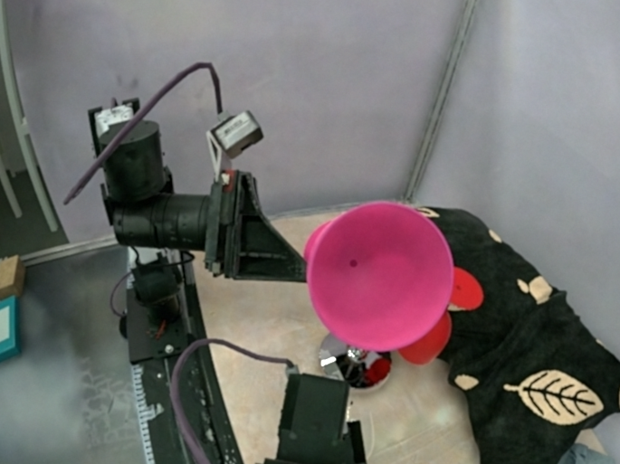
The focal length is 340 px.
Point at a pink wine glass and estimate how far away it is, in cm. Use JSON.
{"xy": [388, 286], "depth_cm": 26.4}
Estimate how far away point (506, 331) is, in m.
0.545
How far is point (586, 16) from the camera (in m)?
0.414
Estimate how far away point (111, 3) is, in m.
0.384
